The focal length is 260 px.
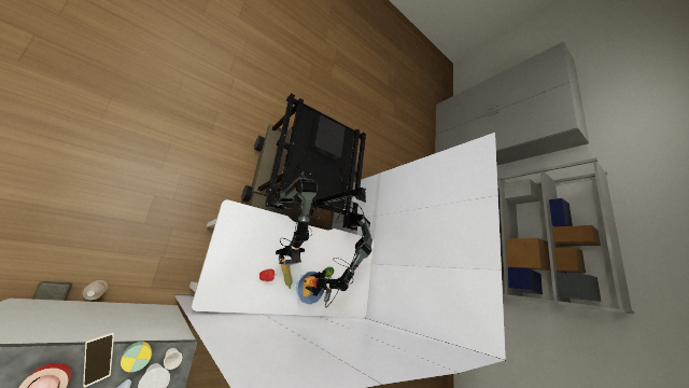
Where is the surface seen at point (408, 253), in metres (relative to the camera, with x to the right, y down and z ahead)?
(0.451, 0.421, 1.813)

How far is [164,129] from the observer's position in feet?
6.614

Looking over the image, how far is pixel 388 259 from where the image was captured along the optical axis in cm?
195.3

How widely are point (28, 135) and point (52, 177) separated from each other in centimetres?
28.0

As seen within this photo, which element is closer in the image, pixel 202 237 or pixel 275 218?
pixel 275 218

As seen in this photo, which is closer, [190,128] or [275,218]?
[275,218]

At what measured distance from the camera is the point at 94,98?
5.890 feet

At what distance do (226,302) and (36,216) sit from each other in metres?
1.296

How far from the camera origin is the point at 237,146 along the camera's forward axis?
7.671ft

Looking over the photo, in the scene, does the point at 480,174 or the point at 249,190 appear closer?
the point at 480,174

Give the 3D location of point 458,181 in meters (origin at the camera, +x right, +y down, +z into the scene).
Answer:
(0.734, -0.080, 1.664)

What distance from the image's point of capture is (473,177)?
158.8 cm

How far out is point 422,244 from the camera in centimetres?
174.3

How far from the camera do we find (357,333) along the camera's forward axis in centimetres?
139.6

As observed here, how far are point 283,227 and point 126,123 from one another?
1.418m

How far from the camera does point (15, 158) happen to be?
5.034 feet

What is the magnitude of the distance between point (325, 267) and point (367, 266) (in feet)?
1.302

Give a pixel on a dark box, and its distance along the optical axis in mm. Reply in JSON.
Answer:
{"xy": [327, 144], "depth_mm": 1893}
